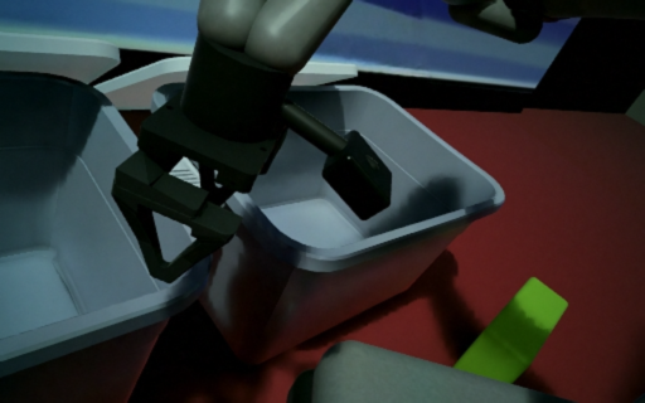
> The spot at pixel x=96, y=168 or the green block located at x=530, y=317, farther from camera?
The green block located at x=530, y=317
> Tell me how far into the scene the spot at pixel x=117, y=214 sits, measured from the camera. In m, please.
Roughly 0.548 m
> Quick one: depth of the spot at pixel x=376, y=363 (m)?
Roughly 0.498 m
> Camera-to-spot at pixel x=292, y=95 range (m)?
Roughly 0.830 m
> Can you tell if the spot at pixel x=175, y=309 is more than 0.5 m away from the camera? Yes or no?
No
